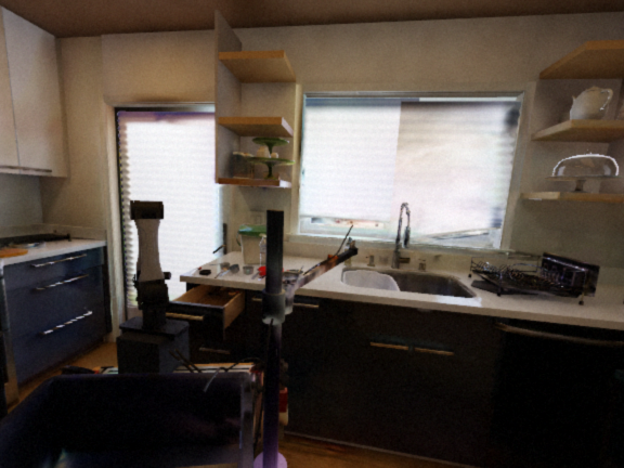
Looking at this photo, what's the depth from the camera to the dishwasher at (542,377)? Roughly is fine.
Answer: 1.2 m
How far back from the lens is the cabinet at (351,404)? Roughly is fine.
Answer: 1.3 m
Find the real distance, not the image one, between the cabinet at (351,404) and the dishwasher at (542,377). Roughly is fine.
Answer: 0.9 m
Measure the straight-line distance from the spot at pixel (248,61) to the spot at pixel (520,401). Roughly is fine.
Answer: 2.2 m
